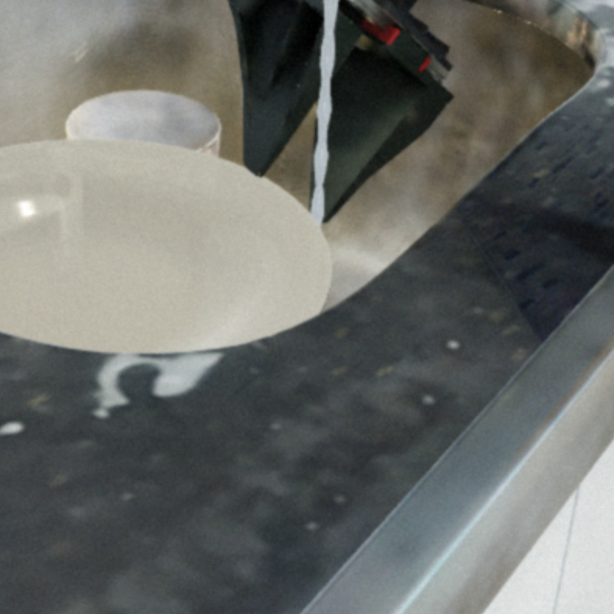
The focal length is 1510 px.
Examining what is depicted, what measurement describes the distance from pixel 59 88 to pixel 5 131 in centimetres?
4.4

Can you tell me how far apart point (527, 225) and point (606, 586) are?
1.052ft

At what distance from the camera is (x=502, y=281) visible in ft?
1.696

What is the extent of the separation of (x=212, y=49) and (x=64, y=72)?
87 millimetres

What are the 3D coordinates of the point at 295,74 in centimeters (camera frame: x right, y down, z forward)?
(-0.5, -10.4, 67.3)

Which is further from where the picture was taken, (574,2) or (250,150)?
(574,2)

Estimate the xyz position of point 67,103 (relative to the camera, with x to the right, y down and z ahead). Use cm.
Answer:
(-13.9, -11.8, 88.1)

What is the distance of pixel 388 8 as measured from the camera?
66.5cm

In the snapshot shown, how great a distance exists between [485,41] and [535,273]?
0.990 ft

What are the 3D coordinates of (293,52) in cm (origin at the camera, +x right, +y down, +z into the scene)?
(-0.6, -11.4, 67.4)

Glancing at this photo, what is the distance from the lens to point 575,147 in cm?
60.5

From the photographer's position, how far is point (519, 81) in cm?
79.0

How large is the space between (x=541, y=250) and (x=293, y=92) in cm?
17.7

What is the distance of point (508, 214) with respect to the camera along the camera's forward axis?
0.556 m

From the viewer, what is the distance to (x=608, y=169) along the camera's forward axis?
1.938 feet

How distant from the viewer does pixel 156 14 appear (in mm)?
875

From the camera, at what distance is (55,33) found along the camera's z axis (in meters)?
0.857

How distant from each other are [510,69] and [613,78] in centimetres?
13.4

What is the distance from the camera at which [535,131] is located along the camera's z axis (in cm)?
61.5
